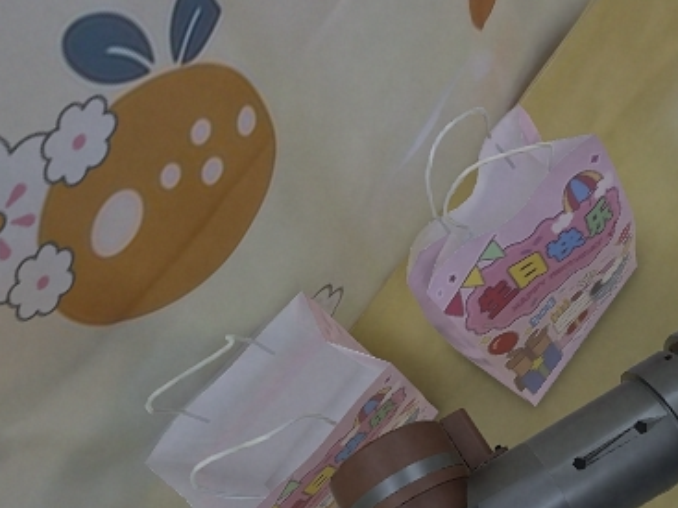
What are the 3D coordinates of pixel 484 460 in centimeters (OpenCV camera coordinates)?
(6.1, 8.7, 31.7)

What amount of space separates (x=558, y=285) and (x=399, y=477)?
0.286 meters

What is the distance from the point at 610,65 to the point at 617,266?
0.225 metres

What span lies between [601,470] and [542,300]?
260 millimetres

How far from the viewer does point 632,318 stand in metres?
0.634

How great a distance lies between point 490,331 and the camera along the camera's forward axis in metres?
0.534

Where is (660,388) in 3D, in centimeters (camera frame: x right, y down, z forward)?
(12.7, 5.3, 29.7)

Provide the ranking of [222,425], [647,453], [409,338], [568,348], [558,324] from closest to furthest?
1. [647,453]
2. [222,425]
3. [558,324]
4. [568,348]
5. [409,338]

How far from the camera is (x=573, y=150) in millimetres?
477

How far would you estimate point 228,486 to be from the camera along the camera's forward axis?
0.578m

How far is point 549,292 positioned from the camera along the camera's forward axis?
1.777 ft

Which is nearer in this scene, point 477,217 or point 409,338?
point 477,217

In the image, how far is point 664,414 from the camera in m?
0.294

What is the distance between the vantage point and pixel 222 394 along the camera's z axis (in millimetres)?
508

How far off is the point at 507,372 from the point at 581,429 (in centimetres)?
28.1

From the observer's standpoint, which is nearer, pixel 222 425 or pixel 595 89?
pixel 222 425

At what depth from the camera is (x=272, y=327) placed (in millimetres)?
496

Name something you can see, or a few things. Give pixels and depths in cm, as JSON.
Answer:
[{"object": "pink paper bag", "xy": [562, 244], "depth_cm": 50.5}]
